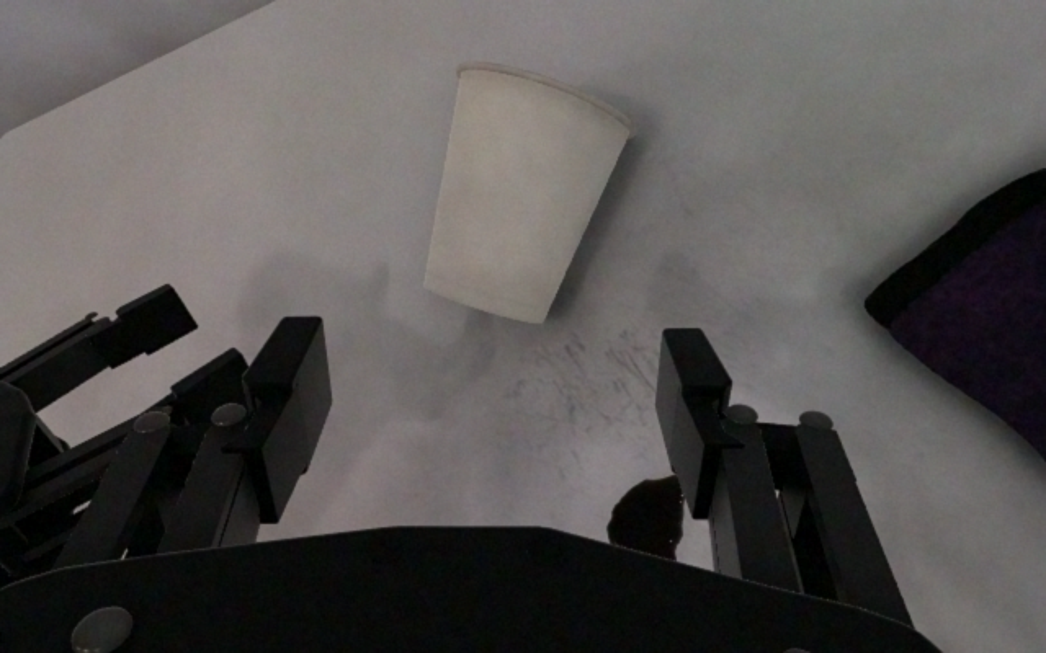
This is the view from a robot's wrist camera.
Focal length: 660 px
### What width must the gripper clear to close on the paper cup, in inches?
2.3 in

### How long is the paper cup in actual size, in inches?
3.3 in

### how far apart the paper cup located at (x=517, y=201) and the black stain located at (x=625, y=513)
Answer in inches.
4.7 in

